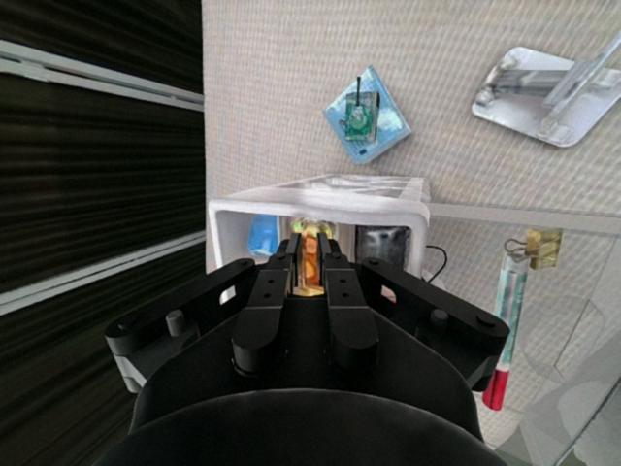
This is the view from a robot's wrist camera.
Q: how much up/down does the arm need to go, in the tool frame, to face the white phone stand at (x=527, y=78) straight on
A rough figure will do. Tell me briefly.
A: About 13 centimeters up.
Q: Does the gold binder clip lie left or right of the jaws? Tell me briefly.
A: Hmm, right.
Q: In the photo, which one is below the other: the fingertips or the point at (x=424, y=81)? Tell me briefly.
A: In the photo, the fingertips are below the point at (x=424, y=81).
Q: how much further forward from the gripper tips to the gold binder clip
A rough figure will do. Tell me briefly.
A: Roughly 1 centimeter.
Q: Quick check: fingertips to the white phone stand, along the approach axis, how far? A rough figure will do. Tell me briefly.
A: Roughly 11 centimeters ahead of the tips.
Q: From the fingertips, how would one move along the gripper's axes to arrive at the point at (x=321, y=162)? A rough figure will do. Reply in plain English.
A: 2 centimeters right, 5 centimeters up and 25 centimeters forward to reach the point at (x=321, y=162).
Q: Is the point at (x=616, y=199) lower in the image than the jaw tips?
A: No.
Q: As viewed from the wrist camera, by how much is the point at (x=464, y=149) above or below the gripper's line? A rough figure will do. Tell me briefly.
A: You need 7 centimeters up.
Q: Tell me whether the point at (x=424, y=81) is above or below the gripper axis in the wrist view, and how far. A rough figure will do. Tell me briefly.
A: A correction of 15 centimeters up.
